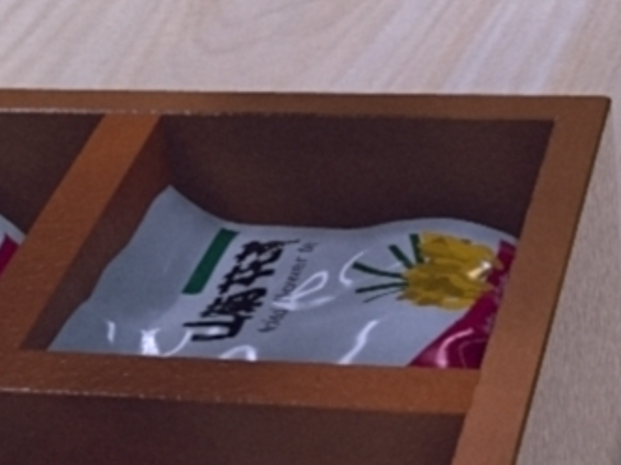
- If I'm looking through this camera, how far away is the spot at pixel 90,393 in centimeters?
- 24.9 centimeters
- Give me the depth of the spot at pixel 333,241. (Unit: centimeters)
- 29.4 centimeters
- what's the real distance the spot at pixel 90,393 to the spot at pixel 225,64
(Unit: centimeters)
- 18.8 centimeters
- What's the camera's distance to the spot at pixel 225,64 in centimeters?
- 43.0 centimeters
